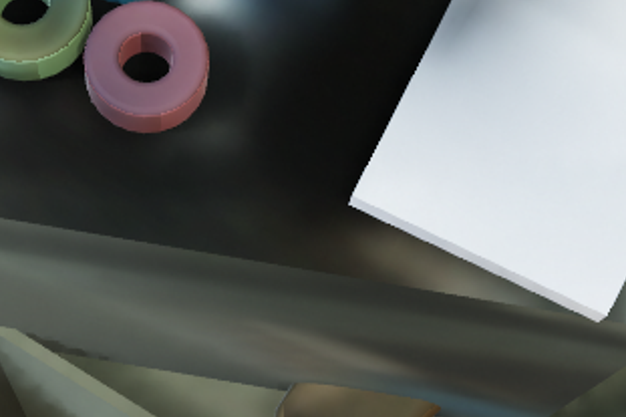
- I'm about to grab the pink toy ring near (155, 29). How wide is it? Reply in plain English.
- Probably around 1.4 inches.
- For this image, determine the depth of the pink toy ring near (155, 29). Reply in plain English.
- Roughly 16.0 inches from the viewpoint.
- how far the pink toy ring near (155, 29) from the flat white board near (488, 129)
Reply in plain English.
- They're about 3.8 inches apart.
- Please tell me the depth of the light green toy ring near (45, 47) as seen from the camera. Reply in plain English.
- About 15.9 inches from the camera.
